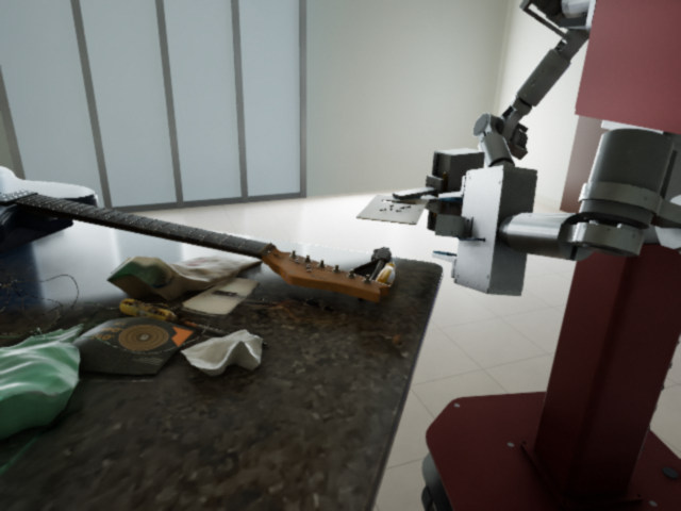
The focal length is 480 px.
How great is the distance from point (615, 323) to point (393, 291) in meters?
0.37

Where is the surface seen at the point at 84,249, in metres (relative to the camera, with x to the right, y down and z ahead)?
(-0.469, -0.011, 0.880)

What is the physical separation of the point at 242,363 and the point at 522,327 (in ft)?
6.14

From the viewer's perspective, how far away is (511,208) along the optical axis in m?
0.53

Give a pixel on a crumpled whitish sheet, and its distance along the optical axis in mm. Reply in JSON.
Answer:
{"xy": [227, 351], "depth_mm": 558}

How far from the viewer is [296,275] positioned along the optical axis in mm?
695

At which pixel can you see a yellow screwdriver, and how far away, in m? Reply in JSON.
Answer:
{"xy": [163, 315], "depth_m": 0.638}

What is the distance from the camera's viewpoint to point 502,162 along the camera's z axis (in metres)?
1.02

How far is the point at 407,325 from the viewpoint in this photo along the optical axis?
2.161 ft

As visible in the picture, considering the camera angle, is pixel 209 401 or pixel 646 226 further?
pixel 209 401

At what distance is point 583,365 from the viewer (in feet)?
2.82

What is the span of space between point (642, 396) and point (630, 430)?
76mm

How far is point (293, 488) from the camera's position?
0.40 m

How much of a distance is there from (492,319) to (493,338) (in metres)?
0.16

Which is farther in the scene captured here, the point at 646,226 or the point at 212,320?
the point at 212,320

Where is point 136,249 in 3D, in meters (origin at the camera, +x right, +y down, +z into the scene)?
(-0.376, -0.011, 0.887)

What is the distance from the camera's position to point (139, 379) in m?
0.53

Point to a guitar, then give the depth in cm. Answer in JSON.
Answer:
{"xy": [57, 211], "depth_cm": 79.8}

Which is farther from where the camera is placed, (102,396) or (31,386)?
(102,396)

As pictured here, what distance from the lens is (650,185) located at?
1.248 ft
